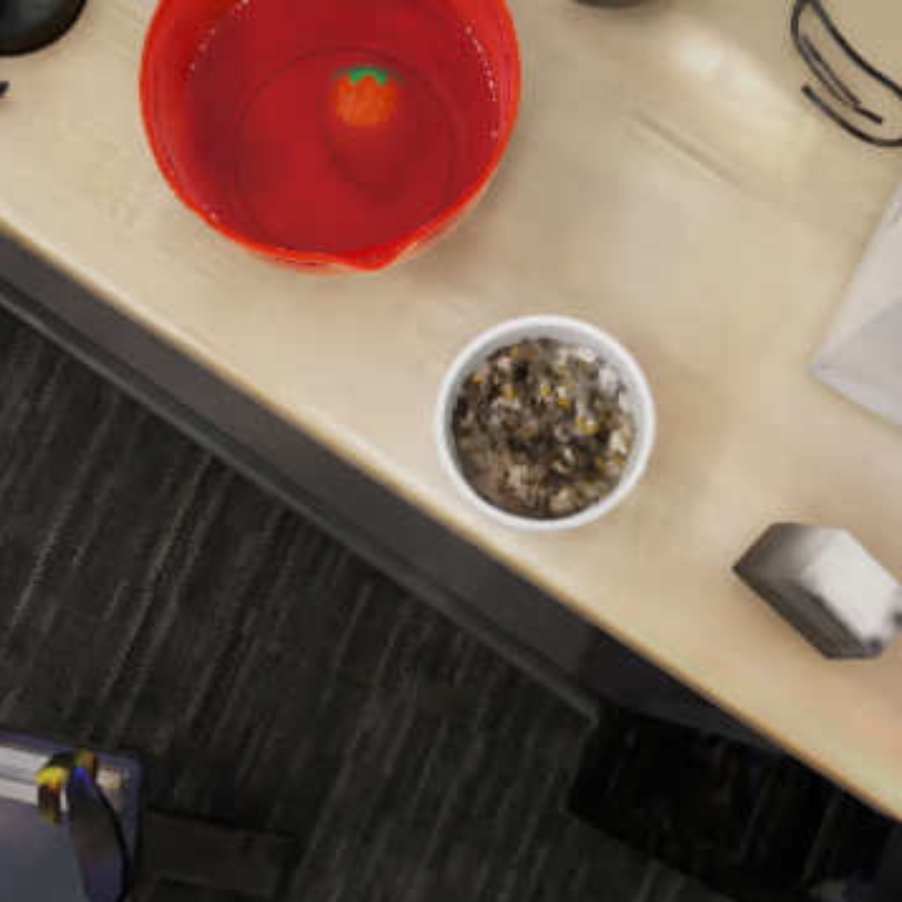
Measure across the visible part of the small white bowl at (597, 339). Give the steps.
True size ≈ 8.0 cm
Edge pixels: (435, 425), (653, 425)
Size in the image = 653 − 435 = 218 px
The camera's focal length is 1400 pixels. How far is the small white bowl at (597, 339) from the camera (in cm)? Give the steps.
Depth = focal length × true size / size in the image = 1400 × 8.0 / 218 = 51.4 cm
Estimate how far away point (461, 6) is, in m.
0.542
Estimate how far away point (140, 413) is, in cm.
155.9
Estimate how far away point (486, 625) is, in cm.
153.6
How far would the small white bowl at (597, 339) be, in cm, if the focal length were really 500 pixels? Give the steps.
Depth = focal length × true size / size in the image = 500 × 8.0 / 218 = 18.3 cm
